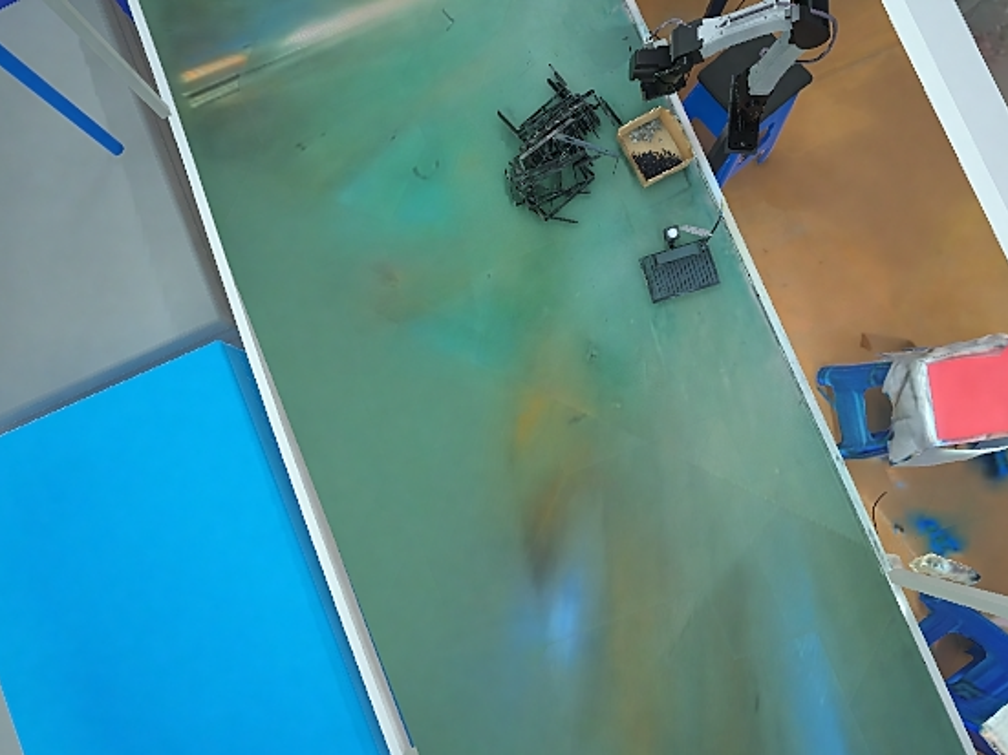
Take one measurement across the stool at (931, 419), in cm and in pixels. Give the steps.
Physical size: about 35.5 cm
Edges: (920, 347), (939, 464)
Apparent size = sqrt((939 - 920)^2 + (464 - 347)^2) = 119 px
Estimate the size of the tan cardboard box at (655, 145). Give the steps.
Physical size: about 17.6 cm
Edges: (640, 115), (669, 173)
Apparent size = sqrt((669 - 640)^2 + (173 - 115)^2) = 65 px
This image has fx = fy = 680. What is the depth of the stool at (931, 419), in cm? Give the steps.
Distance = focal length * physical size / apparent size = 680 * 35.5 / 119 = 202.9 cm
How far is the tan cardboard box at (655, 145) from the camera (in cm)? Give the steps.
Distance = focal length * physical size / apparent size = 680 * 17.6 / 65 = 184.1 cm
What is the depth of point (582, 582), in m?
1.798
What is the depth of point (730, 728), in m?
1.742
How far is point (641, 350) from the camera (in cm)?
180.7
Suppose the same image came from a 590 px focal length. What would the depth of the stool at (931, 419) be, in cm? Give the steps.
Distance = focal length * physical size / apparent size = 590 * 35.5 / 119 = 176.0 cm
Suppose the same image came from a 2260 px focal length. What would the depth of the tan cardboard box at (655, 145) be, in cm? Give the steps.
Distance = focal length * physical size / apparent size = 2260 * 17.6 / 65 = 611.9 cm
